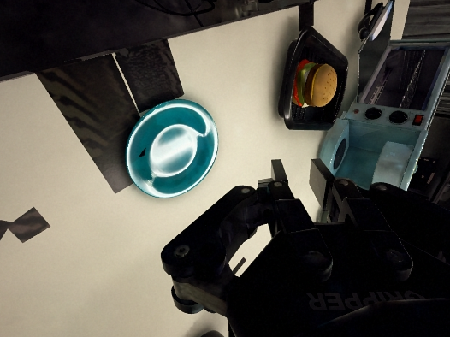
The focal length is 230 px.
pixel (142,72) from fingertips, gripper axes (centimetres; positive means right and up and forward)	(-12.6, +6.7, +6.3)
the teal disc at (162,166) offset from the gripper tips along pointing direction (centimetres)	6.3
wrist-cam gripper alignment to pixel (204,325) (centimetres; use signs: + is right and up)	(-11.7, -34.2)
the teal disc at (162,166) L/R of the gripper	left
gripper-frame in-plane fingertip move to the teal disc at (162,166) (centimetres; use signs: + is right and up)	(-12.4, -2.3)
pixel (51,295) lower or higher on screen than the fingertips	lower
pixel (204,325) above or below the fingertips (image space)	below
